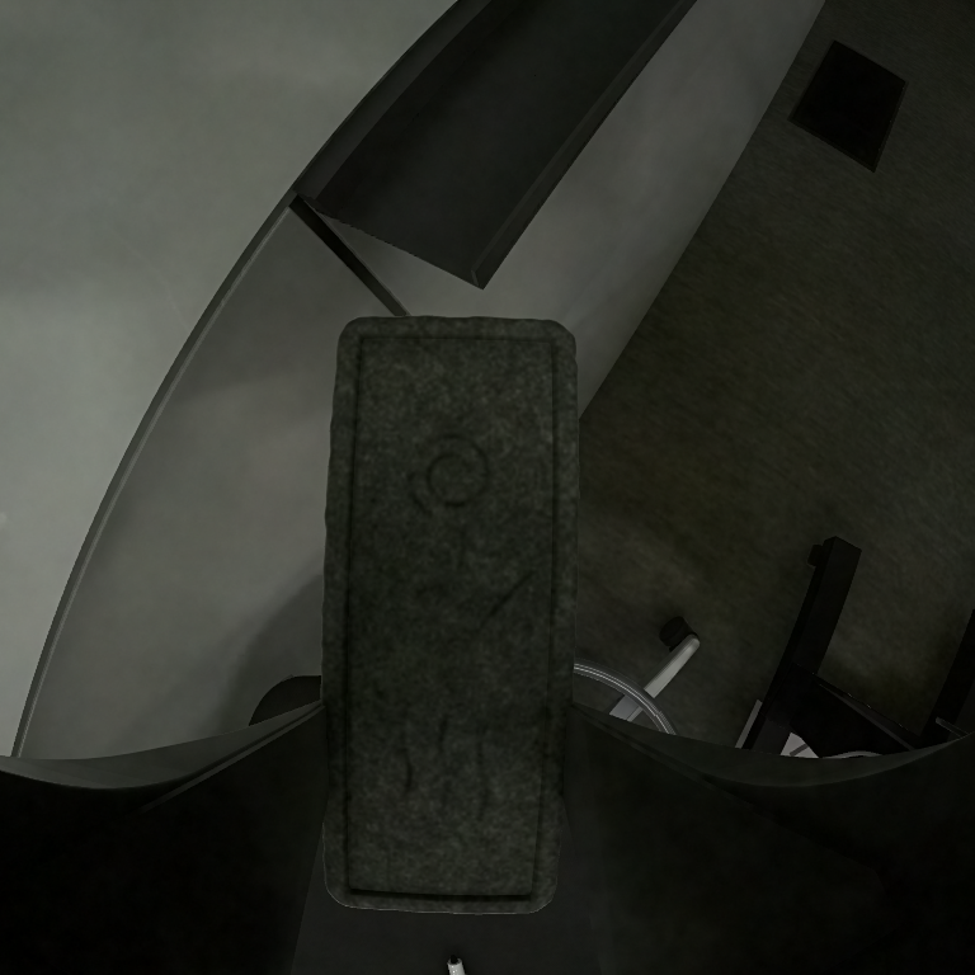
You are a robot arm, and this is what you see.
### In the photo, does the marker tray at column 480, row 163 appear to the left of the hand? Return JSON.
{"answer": false}

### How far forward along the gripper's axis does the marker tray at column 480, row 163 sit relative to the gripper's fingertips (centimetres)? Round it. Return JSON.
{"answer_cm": 14}

